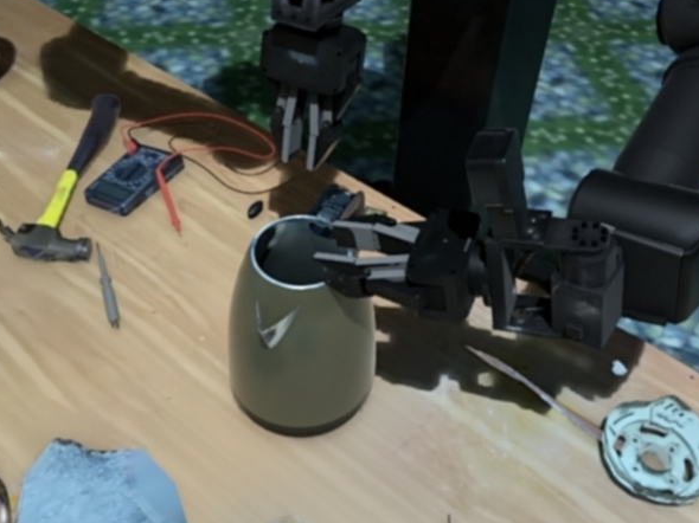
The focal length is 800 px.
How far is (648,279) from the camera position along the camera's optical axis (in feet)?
1.995

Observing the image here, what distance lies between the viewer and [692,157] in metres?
0.660

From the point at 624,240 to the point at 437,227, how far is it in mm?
147

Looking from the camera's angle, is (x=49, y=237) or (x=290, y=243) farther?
(x=49, y=237)

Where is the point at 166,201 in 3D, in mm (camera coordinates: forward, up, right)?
(1015, 77, -231)

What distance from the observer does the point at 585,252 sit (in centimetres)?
57.2

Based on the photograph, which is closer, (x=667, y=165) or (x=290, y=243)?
(x=667, y=165)

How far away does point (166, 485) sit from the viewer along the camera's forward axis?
77.3 cm

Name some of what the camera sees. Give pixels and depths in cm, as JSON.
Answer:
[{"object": "pale slotted disc", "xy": [681, 430], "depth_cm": 81.0}]

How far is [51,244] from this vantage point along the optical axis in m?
0.946

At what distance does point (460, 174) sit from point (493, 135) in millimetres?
647

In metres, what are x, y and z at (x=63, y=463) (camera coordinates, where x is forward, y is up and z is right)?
(0.770, -0.189, -0.268)

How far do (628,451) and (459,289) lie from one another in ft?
1.016

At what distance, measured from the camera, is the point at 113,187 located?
40.12 inches

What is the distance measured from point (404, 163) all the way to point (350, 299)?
603mm

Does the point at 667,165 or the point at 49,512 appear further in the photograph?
the point at 49,512

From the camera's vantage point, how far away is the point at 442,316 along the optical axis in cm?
64.2

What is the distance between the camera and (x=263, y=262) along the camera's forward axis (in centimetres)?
80.1
